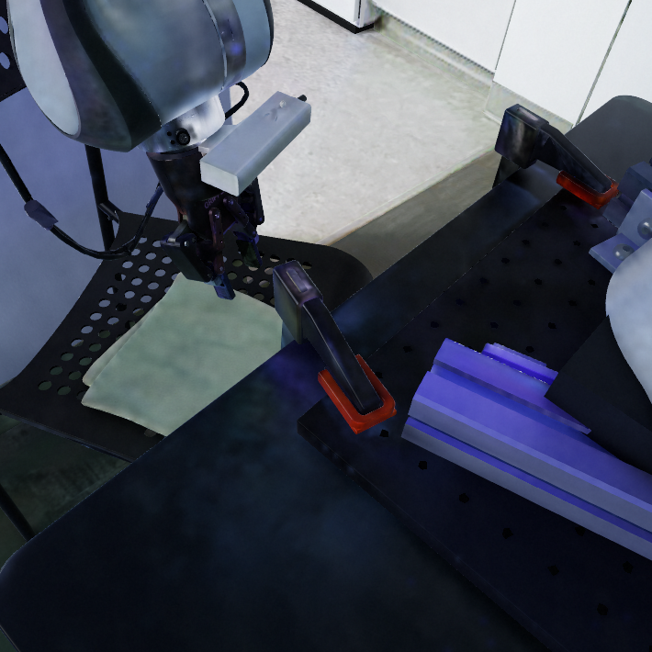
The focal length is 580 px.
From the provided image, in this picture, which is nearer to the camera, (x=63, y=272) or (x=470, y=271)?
(x=470, y=271)

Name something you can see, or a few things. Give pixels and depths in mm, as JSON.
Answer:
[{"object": "black chair", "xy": [46, 414], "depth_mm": 634}]

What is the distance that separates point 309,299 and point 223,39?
0.23 m

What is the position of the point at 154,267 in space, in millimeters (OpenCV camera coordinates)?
(-219, -72, 783)

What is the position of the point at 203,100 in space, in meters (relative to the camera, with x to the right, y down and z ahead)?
(-0.089, -0.165, 0.457)

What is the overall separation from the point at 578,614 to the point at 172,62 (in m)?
0.40

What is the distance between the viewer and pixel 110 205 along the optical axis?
85.5cm

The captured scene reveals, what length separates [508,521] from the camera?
0.855 feet

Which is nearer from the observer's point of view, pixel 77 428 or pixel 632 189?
pixel 632 189

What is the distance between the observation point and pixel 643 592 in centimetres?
24.1

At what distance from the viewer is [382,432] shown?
0.948 ft

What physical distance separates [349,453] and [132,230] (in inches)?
24.75

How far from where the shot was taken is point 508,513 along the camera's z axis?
26.3cm

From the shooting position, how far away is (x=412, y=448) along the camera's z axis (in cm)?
28.3

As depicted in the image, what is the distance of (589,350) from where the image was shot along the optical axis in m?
0.25

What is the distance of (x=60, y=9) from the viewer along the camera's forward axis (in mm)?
356

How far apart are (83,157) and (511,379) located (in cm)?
81.9

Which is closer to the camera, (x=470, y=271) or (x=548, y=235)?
(x=470, y=271)
